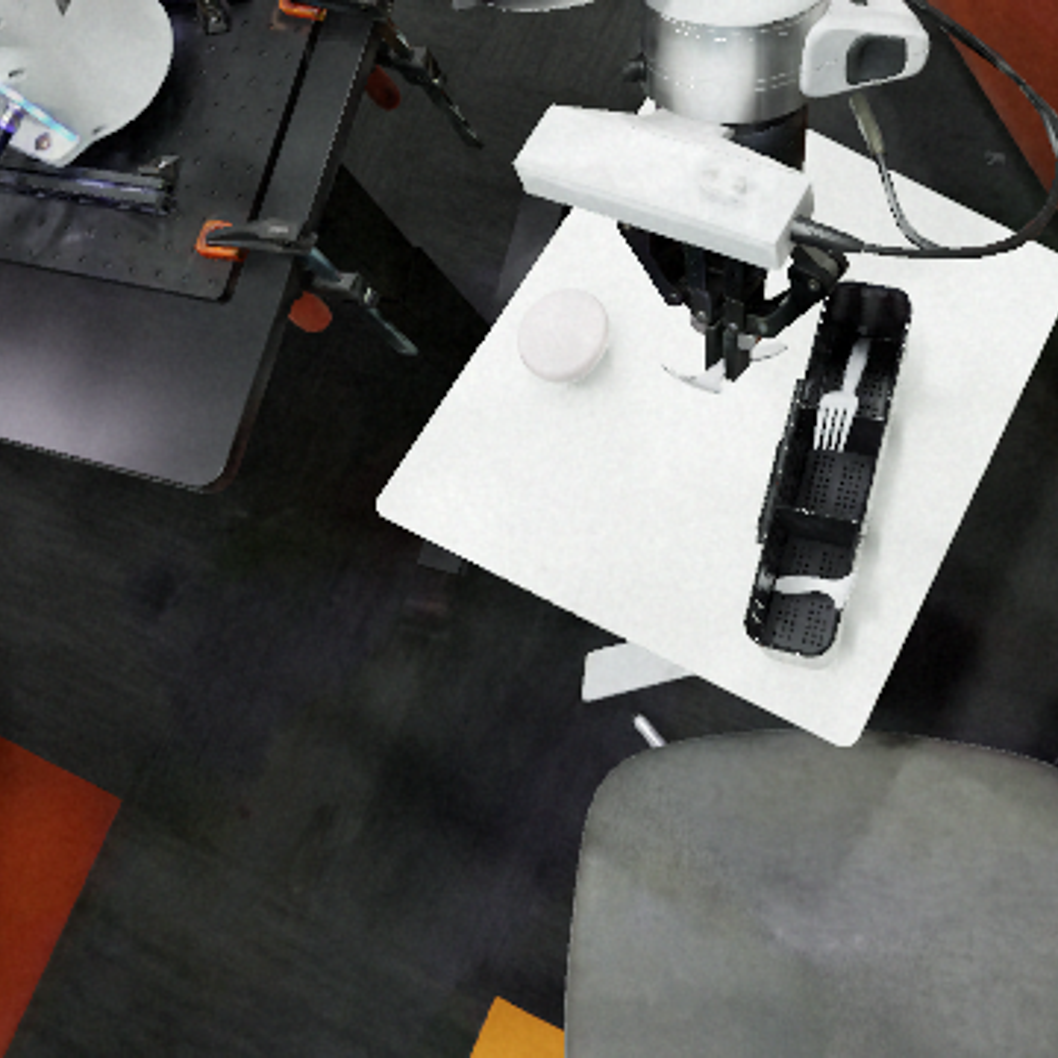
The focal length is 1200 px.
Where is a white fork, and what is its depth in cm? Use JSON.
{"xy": [847, 395], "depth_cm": 82.7}
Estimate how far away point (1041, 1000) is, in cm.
104.1
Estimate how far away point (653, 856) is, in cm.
114.6
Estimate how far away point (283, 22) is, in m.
1.005
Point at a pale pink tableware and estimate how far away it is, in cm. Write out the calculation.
Location: (556, 348)
Opposite edges: (562, 288), (562, 384)
Apparent size = 384 − 288 = 96 px
True size ≈ 7.8 cm
Distance from the camera = focal length × true size ÷ apparent size = 1200 × 7.8 ÷ 96 = 97.5 cm
